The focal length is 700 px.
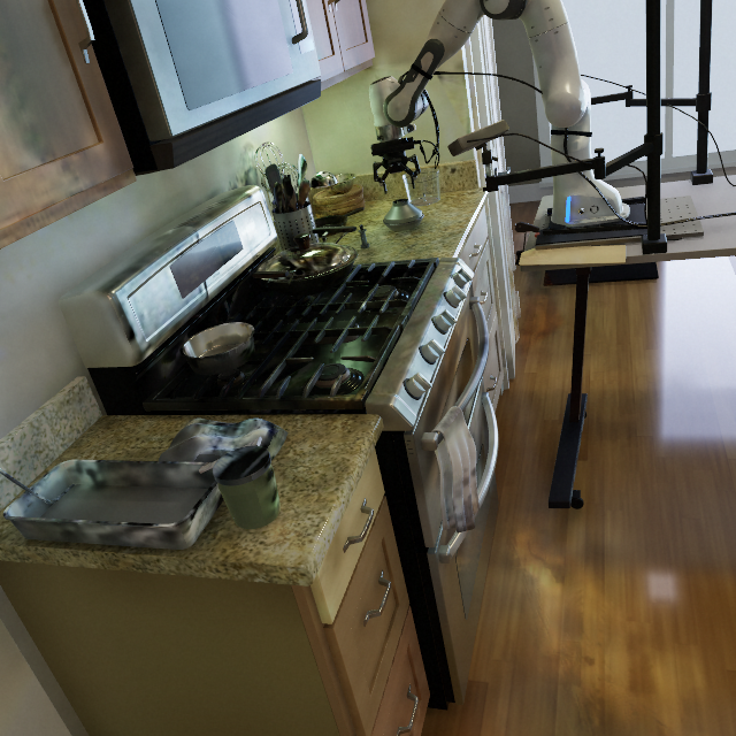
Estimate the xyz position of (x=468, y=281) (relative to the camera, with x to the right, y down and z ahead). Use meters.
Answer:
(0.262, -0.226, 1.827)

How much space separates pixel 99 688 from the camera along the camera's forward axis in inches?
54.76

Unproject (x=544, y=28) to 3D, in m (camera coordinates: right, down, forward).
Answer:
(0.461, -0.888, 1.832)

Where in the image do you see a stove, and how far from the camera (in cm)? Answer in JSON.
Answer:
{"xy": [328, 400], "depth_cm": 135.4}

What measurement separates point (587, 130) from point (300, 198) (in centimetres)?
85.3

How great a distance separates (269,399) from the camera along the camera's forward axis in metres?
1.401

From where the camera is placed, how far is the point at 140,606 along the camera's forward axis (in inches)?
47.58

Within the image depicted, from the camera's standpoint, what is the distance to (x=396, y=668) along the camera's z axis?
1428 mm

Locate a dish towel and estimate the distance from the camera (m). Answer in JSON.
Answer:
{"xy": [462, 473], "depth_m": 1.433}

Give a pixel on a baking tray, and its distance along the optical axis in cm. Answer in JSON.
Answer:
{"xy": [121, 488], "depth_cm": 126.6}

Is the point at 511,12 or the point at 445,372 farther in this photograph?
the point at 511,12

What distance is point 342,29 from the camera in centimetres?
215.2

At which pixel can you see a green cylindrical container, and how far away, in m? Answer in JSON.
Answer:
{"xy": [251, 481], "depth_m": 1.046}

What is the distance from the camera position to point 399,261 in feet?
6.496

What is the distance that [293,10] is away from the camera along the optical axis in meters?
1.640

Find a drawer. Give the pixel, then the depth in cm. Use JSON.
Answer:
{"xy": [368, 629], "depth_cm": 130.2}

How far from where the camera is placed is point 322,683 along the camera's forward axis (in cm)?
117.3

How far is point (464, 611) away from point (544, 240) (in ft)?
3.411

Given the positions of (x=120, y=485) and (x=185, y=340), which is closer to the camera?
(x=120, y=485)

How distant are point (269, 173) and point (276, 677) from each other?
1.427 metres

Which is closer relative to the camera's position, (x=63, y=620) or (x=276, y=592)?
(x=276, y=592)

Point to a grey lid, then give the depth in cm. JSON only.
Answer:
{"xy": [408, 213], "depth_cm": 228.1}

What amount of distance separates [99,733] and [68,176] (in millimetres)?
1157
